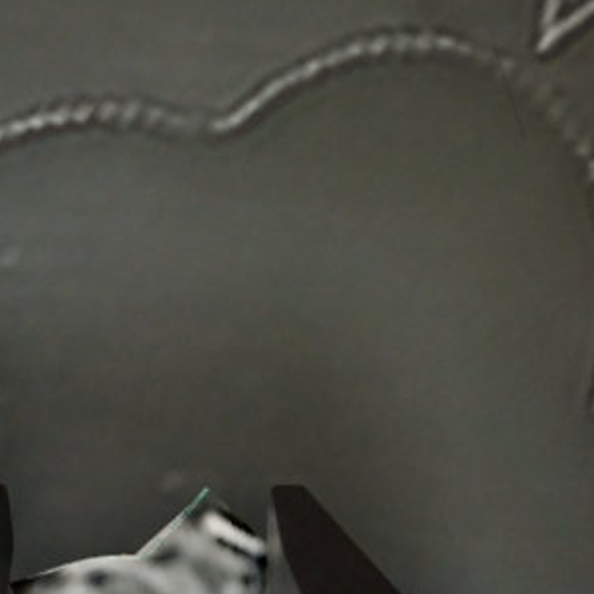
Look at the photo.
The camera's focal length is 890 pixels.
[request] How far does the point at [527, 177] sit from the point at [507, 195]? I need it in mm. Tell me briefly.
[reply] roughly 5 mm
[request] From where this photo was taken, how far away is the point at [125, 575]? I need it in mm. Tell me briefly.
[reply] Depth: 107 mm.
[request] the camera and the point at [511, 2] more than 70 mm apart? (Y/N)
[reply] Y.
